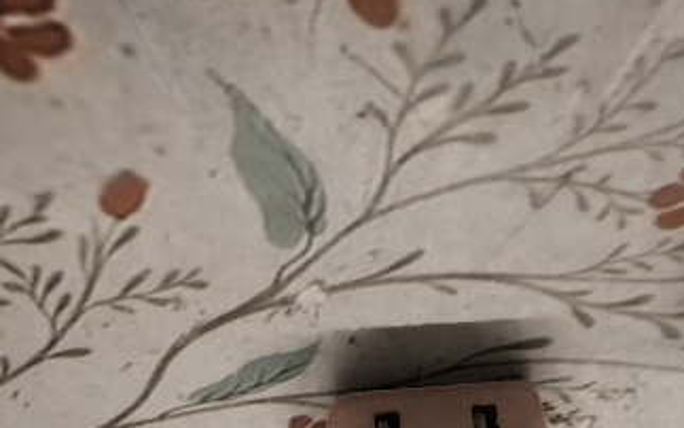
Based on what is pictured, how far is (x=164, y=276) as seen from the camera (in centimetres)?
13.8

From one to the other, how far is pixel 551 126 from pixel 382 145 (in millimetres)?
26

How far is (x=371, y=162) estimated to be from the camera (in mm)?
124

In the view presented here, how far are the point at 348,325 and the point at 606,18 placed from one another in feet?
0.226

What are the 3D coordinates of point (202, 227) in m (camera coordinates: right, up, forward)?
(-0.022, -0.002, 0.132)

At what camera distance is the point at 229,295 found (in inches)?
5.53

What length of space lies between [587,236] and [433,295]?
0.029 meters

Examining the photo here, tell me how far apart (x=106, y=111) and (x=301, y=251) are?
3.7cm

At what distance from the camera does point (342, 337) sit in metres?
0.147

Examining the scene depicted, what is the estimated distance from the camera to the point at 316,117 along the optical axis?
0.119 metres

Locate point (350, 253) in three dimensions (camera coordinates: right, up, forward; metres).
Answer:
(0.002, -0.007, 0.135)

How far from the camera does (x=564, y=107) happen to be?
0.117m

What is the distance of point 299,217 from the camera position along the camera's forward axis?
0.427 feet

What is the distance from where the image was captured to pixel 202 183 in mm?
126

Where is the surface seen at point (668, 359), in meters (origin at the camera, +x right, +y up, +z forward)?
(0.064, -0.028, 0.150)

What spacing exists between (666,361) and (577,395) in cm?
1.9

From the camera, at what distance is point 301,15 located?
11.0cm
